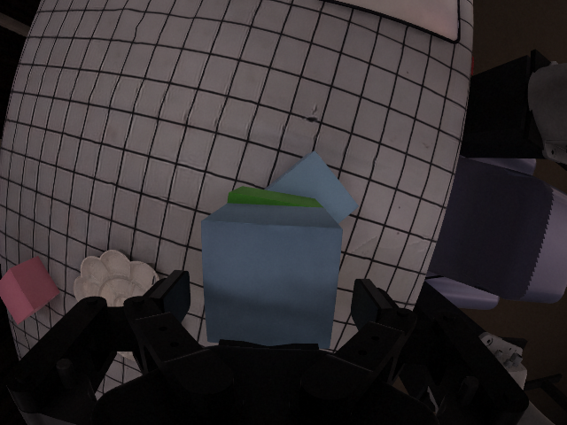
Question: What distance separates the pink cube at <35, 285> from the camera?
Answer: 0.316 m

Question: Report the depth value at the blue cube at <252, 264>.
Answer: 0.143 m

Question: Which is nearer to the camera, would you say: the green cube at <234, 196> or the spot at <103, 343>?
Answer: the spot at <103, 343>

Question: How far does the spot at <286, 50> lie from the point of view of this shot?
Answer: 0.316 m

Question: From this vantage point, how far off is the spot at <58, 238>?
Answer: 0.344 m

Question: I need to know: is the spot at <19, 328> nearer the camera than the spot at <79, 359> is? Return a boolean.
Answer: false

